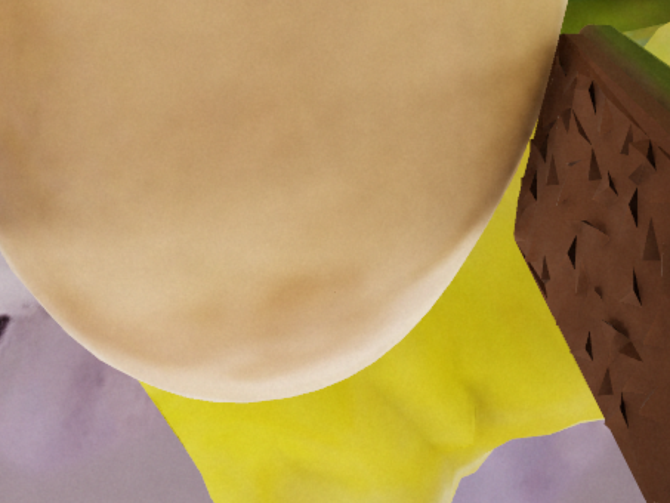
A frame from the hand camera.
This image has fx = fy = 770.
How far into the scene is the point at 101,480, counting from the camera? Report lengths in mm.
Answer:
1181
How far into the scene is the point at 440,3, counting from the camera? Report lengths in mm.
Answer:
61
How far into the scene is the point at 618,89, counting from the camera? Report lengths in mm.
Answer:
69
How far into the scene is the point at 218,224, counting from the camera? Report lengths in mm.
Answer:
69
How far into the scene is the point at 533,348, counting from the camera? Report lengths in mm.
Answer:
195
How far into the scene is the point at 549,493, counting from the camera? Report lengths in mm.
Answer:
1085
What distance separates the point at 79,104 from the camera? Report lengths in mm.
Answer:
60
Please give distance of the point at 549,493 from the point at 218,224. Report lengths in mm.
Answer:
1110
